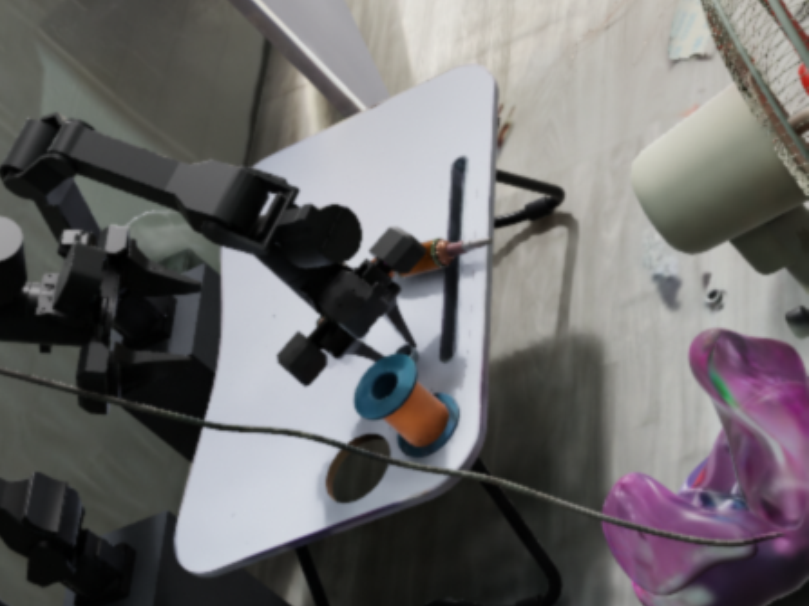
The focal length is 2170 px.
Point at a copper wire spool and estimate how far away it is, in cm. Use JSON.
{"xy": [379, 398], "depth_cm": 213.9}
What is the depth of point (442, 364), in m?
2.210
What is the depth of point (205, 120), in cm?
311.2
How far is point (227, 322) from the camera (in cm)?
250.1
